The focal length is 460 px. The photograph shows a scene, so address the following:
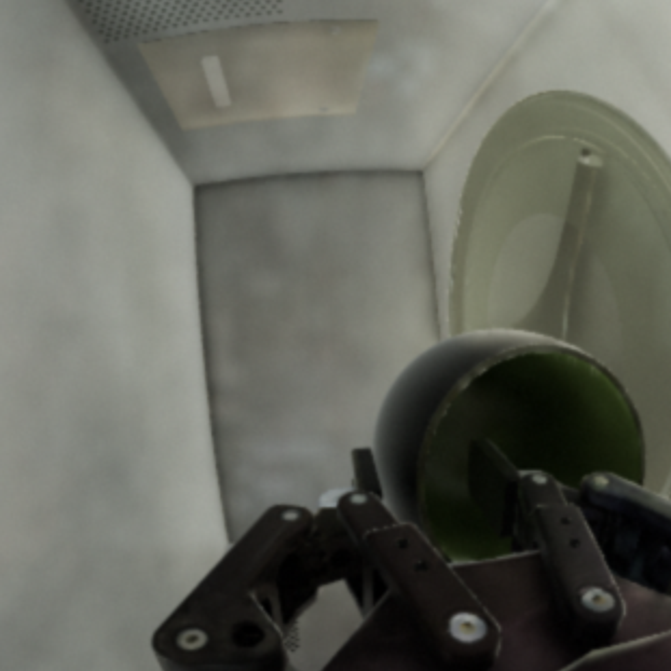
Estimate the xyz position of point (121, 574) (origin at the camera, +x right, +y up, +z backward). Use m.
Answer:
(-0.093, -0.100, -0.163)

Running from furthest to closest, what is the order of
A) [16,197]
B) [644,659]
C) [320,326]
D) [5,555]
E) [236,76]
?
[320,326]
[236,76]
[16,197]
[5,555]
[644,659]

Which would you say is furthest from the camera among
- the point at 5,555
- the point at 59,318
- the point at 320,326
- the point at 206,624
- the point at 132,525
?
the point at 320,326

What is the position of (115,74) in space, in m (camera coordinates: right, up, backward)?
(-0.116, 0.147, -0.206)

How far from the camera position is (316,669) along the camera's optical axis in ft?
0.697

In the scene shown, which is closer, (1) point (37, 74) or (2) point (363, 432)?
(1) point (37, 74)

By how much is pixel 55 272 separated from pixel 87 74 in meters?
0.103

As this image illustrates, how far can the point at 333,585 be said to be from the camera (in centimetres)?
31.2

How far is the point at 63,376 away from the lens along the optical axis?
0.147 m

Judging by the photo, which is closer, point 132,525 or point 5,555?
point 5,555

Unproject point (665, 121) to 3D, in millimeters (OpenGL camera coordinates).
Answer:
(117, 83, -125)

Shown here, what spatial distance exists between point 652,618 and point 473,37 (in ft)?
0.867

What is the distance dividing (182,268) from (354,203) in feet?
0.554

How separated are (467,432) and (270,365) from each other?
0.216 metres

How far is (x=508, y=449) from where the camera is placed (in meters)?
0.240

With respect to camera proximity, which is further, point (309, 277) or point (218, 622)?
point (309, 277)

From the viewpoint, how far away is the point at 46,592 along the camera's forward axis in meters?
0.106

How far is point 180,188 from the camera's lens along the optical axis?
36.0 cm

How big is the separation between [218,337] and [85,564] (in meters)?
0.286

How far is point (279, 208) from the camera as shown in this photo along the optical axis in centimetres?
41.6

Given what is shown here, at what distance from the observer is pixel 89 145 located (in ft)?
0.588

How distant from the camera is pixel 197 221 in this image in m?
0.410

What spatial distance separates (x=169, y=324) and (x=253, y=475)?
17.8cm
